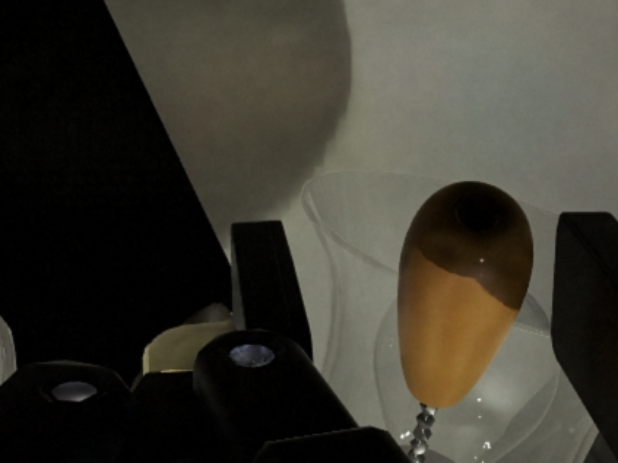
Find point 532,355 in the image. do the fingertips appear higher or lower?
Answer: Higher.
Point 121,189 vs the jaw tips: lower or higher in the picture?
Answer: Higher.
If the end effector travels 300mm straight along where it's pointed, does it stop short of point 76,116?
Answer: Yes.
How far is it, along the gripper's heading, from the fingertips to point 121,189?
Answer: About 379mm.
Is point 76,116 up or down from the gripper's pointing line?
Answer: Down.
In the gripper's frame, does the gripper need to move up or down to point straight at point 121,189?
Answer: Down.
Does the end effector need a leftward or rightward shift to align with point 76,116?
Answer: Left.
